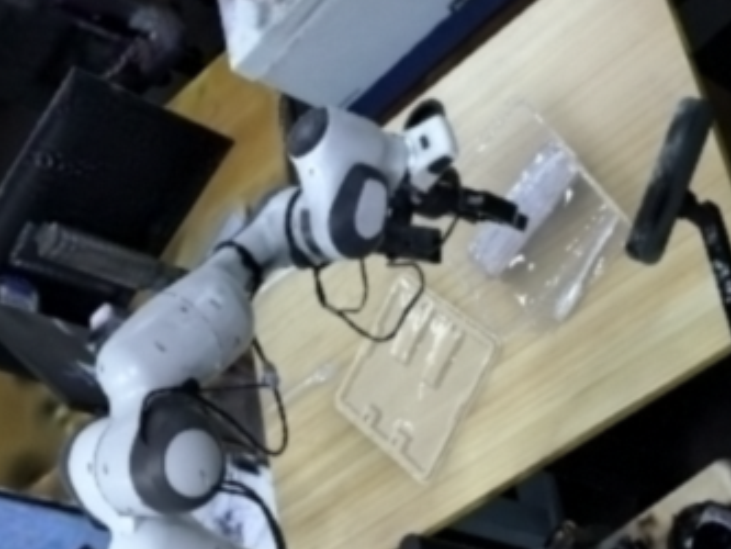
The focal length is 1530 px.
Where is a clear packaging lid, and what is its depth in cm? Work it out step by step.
Location: (444, 350)
Endpoints: (379, 445), (454, 305)
Size in the image = sqrt((454 - 379)^2 + (445 - 305)^2) = 159 px
True size ≈ 23.3 cm
Distance from the camera = focal length * true size / size in the image = 1530 * 23.3 / 159 = 224.2 cm
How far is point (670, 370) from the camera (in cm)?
190.3
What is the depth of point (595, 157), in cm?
210.2
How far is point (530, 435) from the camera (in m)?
2.040
